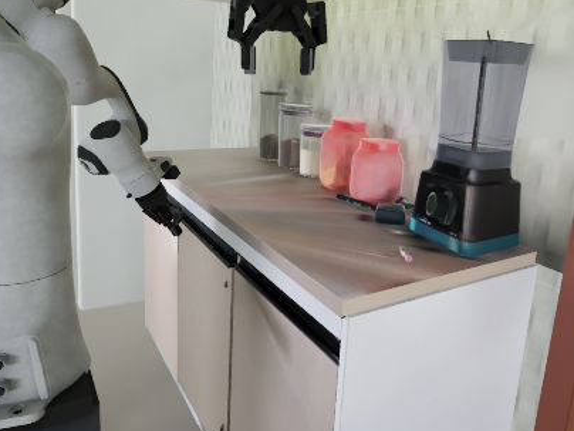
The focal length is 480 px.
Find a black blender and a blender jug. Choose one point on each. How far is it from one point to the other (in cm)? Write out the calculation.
Black blender: pixel (442, 208), depth ≈ 91.8 cm
Blender jug: pixel (480, 94), depth ≈ 83.2 cm
Offset across the image ≈ 20.9 cm
Depth offset = 91.8 - 83.2 = 8.6 cm
Total distance = sqrt(offset across the image^2 + depth offset^2) = sqrt(20.9^2 + 8.6^2) = 22.6 cm
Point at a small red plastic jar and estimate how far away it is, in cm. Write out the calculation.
Location: (381, 184)
Opposite edges: (351, 174), (401, 179)
Size in pixels = sqrt((401 - 351)^2 + (179 - 174)^2) = 50 px
True size ≈ 12.7 cm
Depth = focal length * true size / size in pixels = 480 * 12.7 / 50 = 121.9 cm
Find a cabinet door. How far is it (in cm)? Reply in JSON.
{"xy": [158, 295], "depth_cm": 168.9}
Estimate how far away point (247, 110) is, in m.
2.094
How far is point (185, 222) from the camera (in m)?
1.350
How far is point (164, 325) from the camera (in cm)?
164.7
